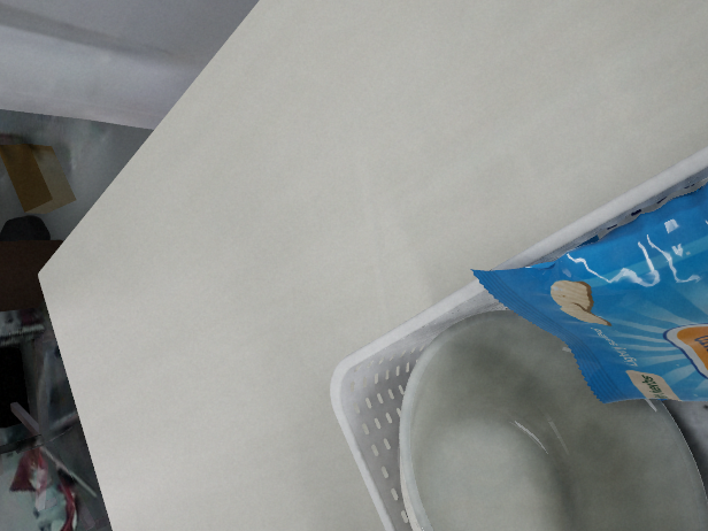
The camera depth at the point at 521,332 is 8.8 inches.
The point at 591,290 and the point at 451,408 sit about 4.4 inches from each other.
Along the camera's viewing axis, the point at 394,287 is 11.8 inches out.
